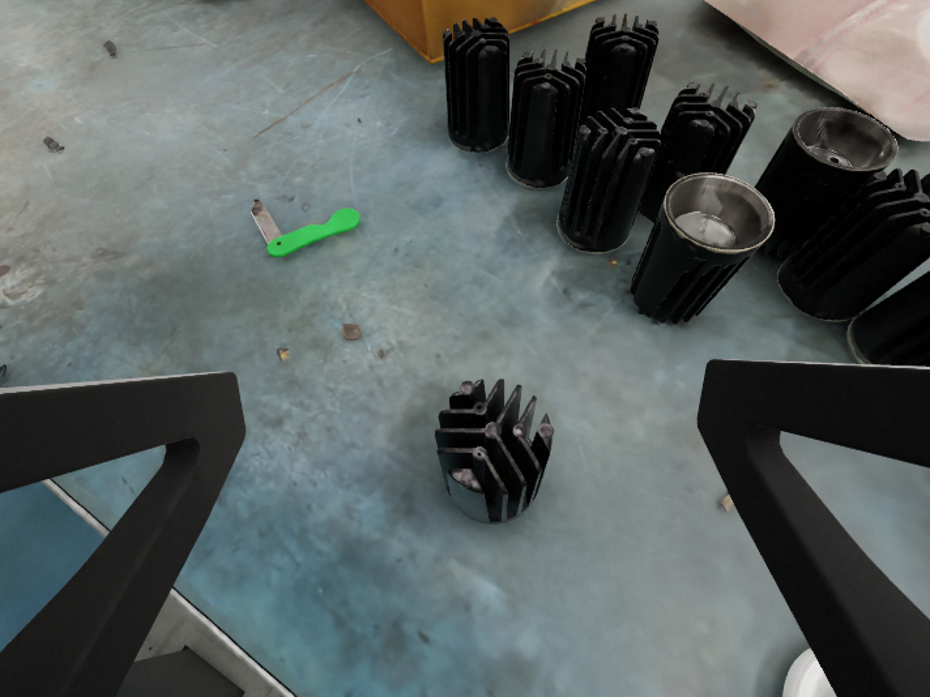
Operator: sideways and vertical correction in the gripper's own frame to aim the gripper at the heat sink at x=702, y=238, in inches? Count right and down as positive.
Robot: (4.7, -0.4)
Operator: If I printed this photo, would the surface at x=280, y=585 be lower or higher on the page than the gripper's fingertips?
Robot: lower
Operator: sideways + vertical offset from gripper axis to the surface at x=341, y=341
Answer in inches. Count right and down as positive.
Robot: (-3.0, 2.1)
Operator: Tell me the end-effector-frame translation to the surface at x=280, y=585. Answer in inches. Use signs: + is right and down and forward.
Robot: (-3.5, 5.5, 3.3)
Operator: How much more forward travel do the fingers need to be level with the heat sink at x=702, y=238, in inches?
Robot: 6.1
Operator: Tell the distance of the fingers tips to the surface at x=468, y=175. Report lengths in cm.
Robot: 27.9
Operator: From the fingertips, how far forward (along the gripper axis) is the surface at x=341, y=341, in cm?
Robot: 17.7
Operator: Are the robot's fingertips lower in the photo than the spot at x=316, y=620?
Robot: no
